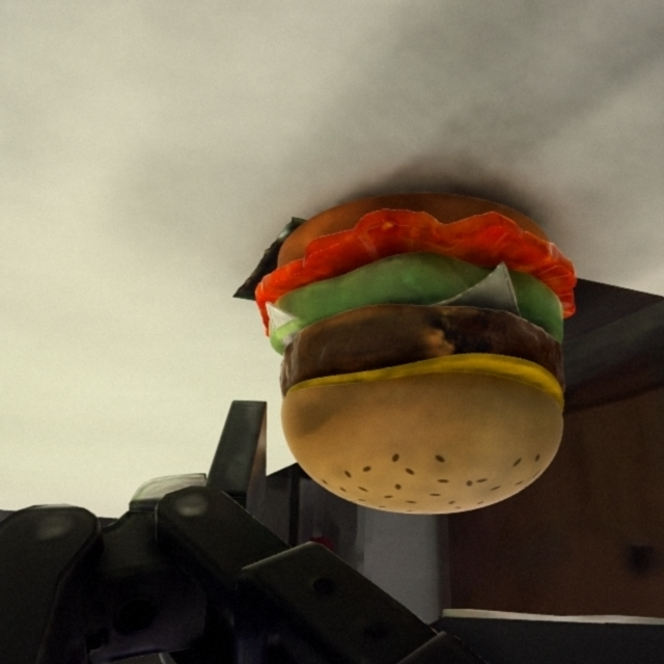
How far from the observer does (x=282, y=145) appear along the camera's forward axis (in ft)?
0.515

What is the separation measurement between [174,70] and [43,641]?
0.094 meters

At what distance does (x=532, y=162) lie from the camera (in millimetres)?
161

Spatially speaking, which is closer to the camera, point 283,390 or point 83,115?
point 83,115

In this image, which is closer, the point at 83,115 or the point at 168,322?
the point at 83,115

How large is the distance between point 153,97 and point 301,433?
0.074m

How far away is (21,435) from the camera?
395 millimetres

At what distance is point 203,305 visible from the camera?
0.234 m

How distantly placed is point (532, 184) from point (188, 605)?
111 millimetres

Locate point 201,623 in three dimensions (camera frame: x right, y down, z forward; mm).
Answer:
(-19, 43, 115)

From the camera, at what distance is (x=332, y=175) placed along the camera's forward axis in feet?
0.548

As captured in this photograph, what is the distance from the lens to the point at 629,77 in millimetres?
136

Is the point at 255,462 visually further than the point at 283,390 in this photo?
No

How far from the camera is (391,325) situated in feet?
0.521

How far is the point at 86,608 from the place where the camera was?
0.352ft

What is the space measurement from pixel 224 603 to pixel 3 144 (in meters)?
0.107

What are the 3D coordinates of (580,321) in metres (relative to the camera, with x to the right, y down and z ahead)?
(0.076, -0.003, 0.241)
